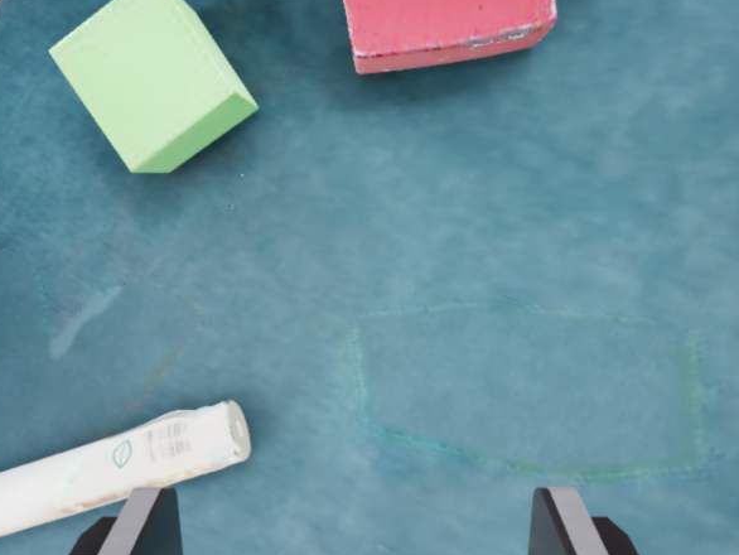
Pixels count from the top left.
Of the green cube near (126, 75) and the long white cylinder near (149, 458), which lies nearer to the camera? Reply in plain English.
Going with the green cube.
how about pixel (177, 449), is it farther than 600 mm from the camera
Reply YES or NO.
NO
Does pixel (163, 56) sit beyond the 200 mm mark from the camera? Reply YES or NO.
YES
Where along the depth axis is pixel (140, 539), counting from the camera? In millimeters, please. Reply in plain English.
Close to 112 mm.
Tell me the distance from the viewpoint to pixel (114, 75). In millimeters, please. Reply in plain English.
Estimated at 350 mm.
Which lies at a shorter distance from the camera: pixel (131, 462) or pixel (179, 71)? Reply in plain English.
That would be pixel (179, 71).
How far away from the viewer does pixel (136, 70) sit? In millimeters, please. Reply in plain English.
About 350 mm.
